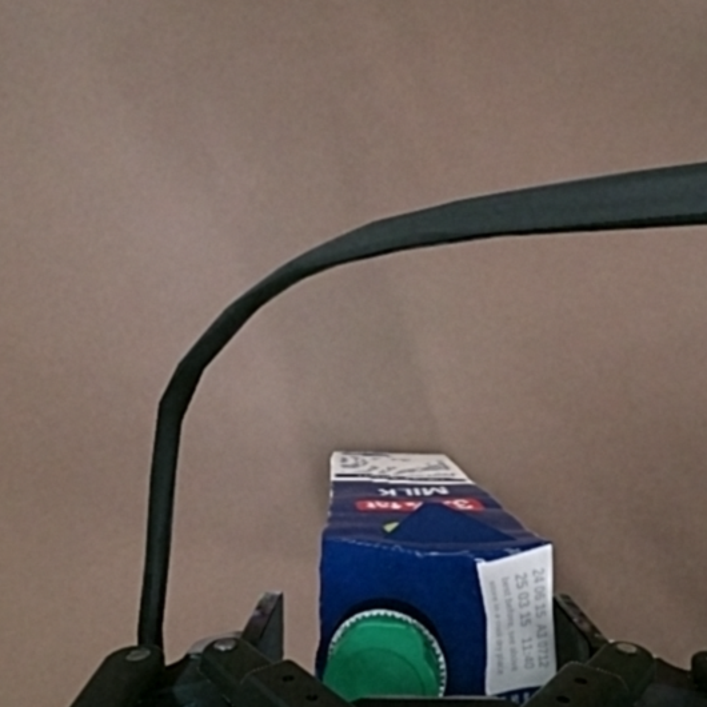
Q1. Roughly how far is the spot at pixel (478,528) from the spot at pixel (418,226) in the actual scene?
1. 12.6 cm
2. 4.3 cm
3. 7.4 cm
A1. 1. 12.6 cm

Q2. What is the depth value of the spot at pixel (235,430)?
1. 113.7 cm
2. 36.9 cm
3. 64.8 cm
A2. 2. 36.9 cm

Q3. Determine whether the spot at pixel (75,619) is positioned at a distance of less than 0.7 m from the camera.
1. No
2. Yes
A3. 2. Yes

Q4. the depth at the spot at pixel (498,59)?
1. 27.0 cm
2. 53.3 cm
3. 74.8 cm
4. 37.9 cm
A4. 4. 37.9 cm

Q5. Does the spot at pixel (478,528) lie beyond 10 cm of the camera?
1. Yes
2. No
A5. 1. Yes

